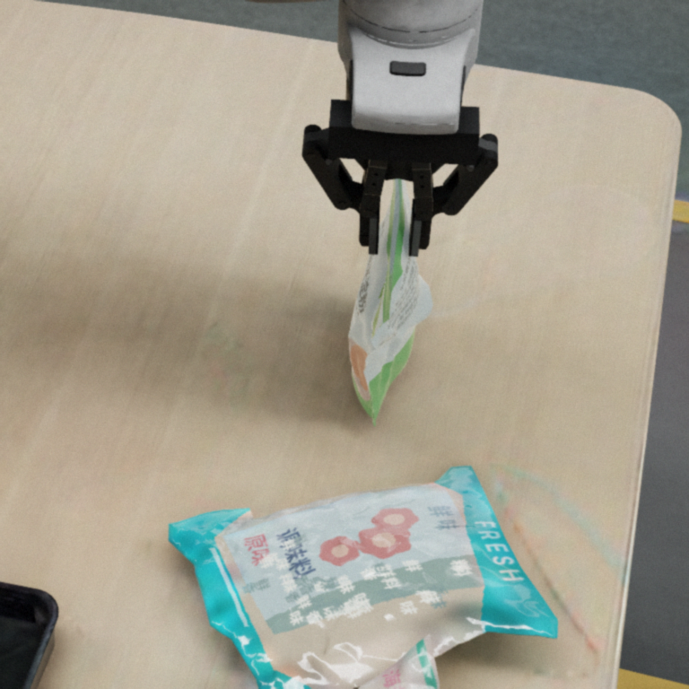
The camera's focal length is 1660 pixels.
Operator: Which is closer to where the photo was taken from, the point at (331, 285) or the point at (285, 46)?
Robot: the point at (331, 285)
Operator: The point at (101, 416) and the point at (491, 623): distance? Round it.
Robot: around 0.4 meters
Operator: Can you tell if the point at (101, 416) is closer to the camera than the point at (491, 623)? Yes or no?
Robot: no
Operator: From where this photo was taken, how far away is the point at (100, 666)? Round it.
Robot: around 1.1 meters
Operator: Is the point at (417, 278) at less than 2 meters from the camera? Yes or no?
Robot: yes
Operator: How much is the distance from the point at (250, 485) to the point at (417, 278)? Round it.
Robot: around 0.2 meters
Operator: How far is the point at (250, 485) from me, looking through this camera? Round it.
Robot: around 1.2 meters
